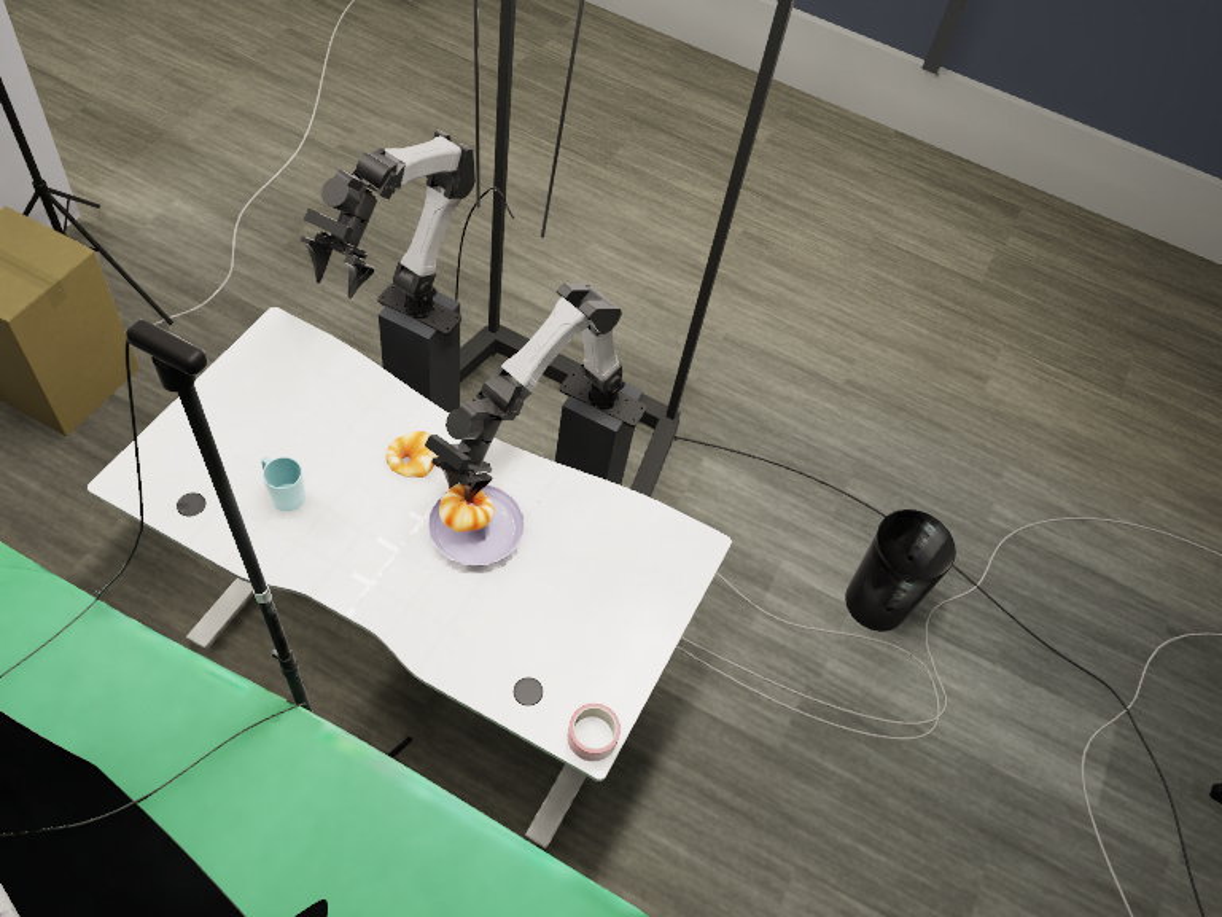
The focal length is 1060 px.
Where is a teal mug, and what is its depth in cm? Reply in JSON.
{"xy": [288, 499], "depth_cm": 214.0}
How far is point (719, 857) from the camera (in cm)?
258.3
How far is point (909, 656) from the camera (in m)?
2.956
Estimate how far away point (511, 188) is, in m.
3.837
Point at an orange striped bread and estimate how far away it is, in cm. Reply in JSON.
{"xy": [470, 516], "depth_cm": 211.8}
